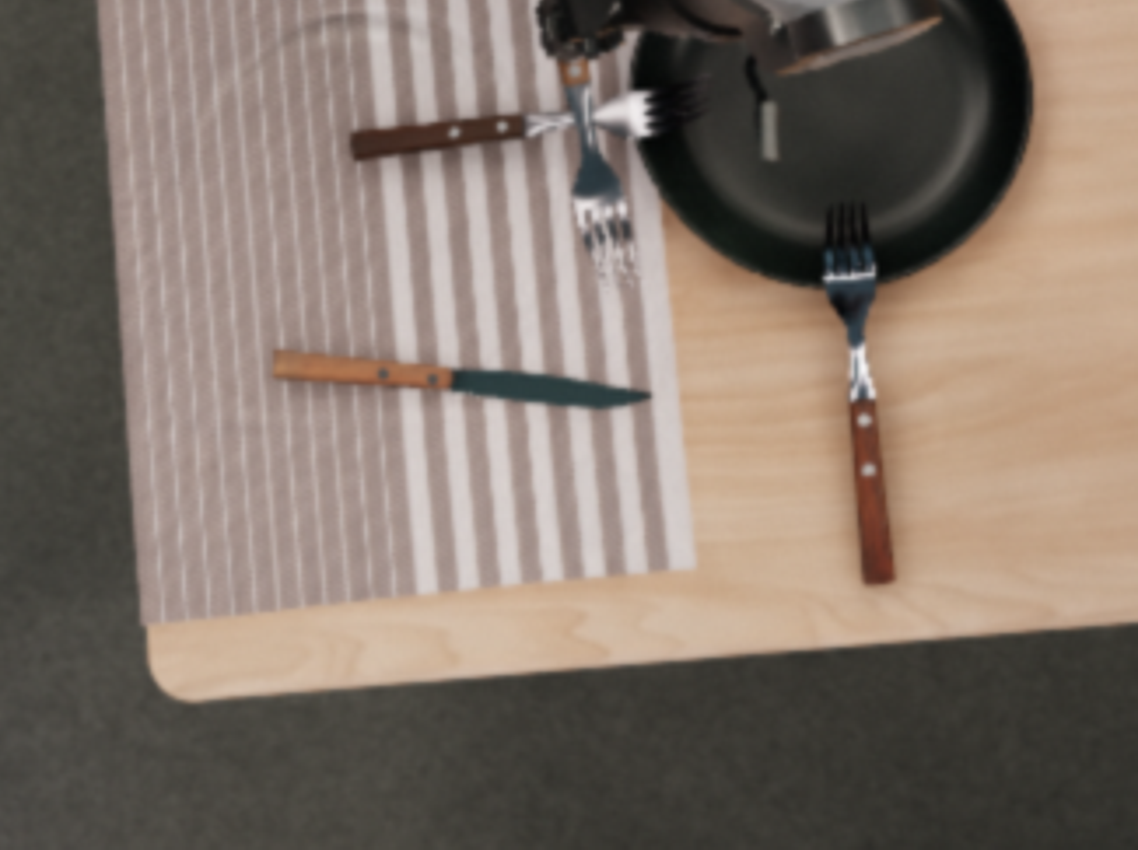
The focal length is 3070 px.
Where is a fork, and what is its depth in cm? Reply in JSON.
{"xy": [877, 550], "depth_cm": 161.5}
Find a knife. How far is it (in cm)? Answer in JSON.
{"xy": [355, 369], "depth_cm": 166.6}
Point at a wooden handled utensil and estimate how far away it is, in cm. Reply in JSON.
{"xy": [604, 190], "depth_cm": 152.3}
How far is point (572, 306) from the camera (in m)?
1.67
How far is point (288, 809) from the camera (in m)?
2.23
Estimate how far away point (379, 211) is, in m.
1.69
